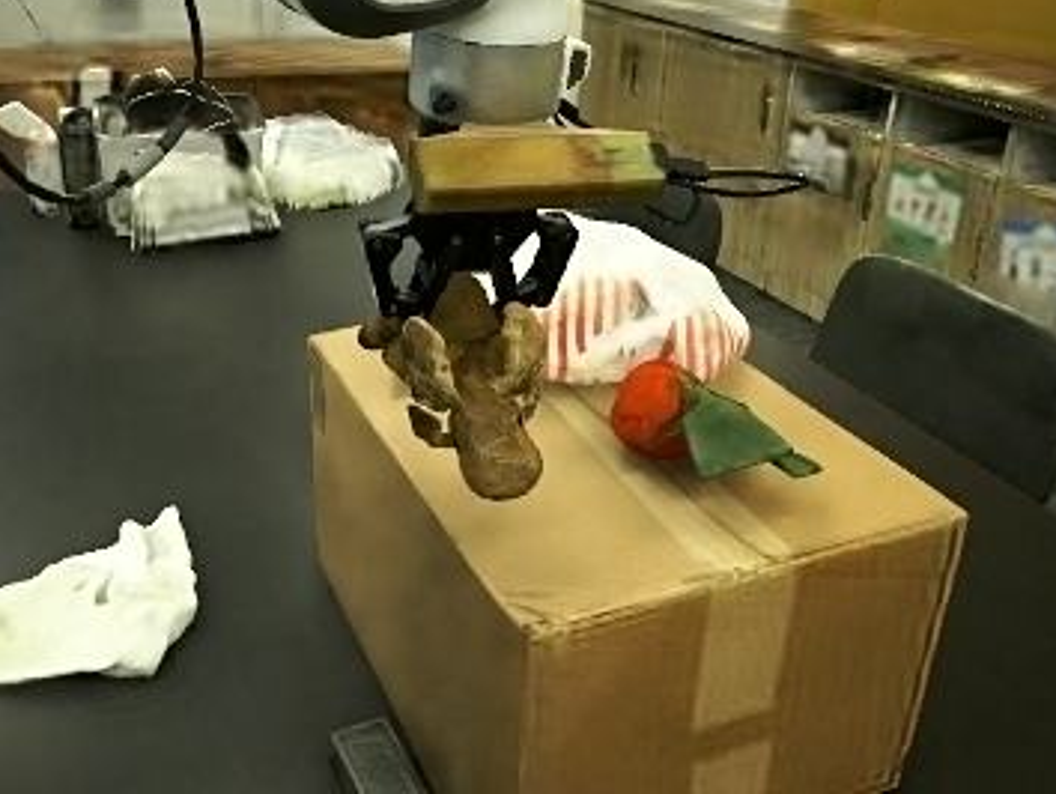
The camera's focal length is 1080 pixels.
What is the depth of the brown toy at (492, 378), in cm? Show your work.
Real span ~ 9.7 cm
Edges: (411, 427), (545, 347)
Span in the image = sqrt((545 - 411)**2 + (427 - 347)**2) = 156 px
Distance = focal length * real span / span in the image = 1080 * 9.7 / 156 = 67.2 cm
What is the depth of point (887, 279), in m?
1.864
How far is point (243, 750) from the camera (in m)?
0.898
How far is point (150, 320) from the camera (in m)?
1.697
